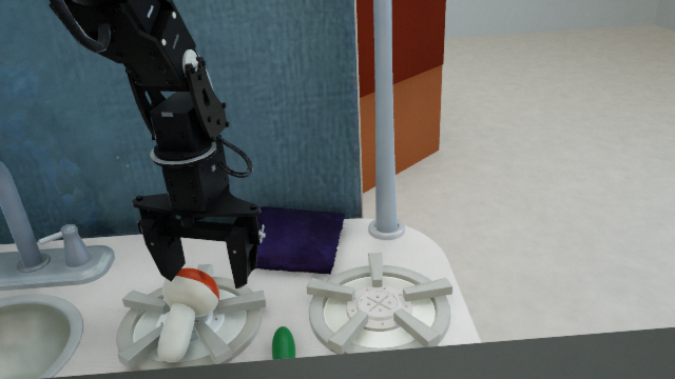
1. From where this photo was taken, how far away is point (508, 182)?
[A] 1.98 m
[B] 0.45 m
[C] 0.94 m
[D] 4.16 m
A
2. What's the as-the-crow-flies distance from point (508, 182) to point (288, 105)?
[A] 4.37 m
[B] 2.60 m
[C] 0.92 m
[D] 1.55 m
D
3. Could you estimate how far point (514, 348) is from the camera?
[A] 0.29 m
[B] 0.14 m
A
